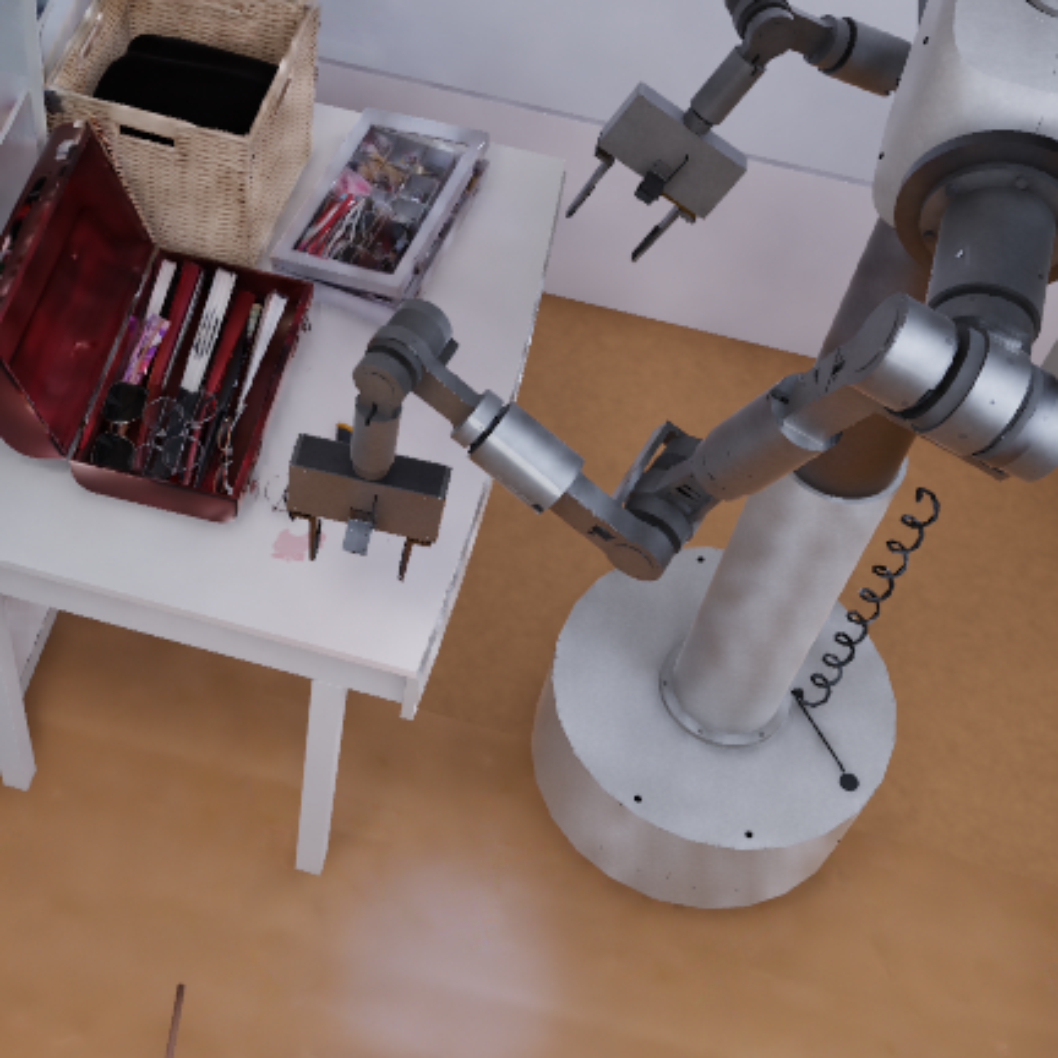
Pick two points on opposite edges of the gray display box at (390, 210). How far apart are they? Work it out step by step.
Real span ≈ 20.7 cm
Edges: (323, 172), (450, 244)
Span in pixels = √((450 - 323)² + (244 - 172)²) = 146 px
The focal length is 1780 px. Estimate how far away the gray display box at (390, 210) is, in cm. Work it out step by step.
Distance from the camera = focal length × real span / span in pixels = 1780 × 20.7 / 146 = 252.4 cm
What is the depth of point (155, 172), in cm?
232.7
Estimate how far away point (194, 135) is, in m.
2.248
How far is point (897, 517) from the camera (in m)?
3.177
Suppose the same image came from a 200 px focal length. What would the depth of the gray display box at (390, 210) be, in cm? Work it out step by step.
Distance from the camera = focal length × real span / span in pixels = 200 × 20.7 / 146 = 28.4 cm
